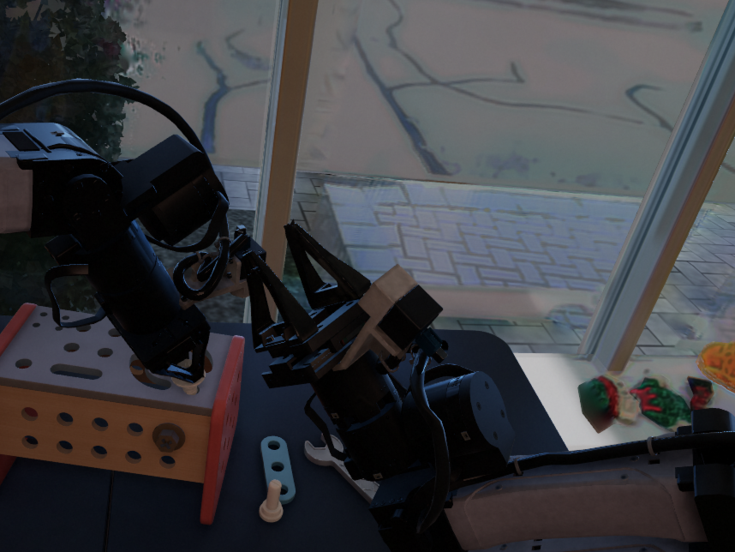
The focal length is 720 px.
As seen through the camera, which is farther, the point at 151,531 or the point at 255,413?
the point at 255,413

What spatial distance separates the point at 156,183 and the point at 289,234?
0.109 m

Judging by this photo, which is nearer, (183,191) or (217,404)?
(183,191)

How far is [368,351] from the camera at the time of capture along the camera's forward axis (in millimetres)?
548

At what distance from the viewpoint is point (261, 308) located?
0.542 meters

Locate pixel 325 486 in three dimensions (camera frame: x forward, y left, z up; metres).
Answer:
(0.840, 0.050, -0.249)

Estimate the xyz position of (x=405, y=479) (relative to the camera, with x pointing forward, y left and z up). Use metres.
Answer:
(0.568, -0.030, -0.163)

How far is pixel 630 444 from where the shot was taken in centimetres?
50.0

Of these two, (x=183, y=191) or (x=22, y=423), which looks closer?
(x=183, y=191)

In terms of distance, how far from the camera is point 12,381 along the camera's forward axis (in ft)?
2.238

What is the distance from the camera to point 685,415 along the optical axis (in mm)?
1678

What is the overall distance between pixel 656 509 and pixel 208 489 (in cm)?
44.0

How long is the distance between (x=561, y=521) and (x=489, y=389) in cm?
10.7

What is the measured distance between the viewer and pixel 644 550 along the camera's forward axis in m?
0.514

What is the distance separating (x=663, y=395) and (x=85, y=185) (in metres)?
1.578

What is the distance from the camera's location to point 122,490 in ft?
2.560

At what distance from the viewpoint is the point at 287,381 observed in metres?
0.527
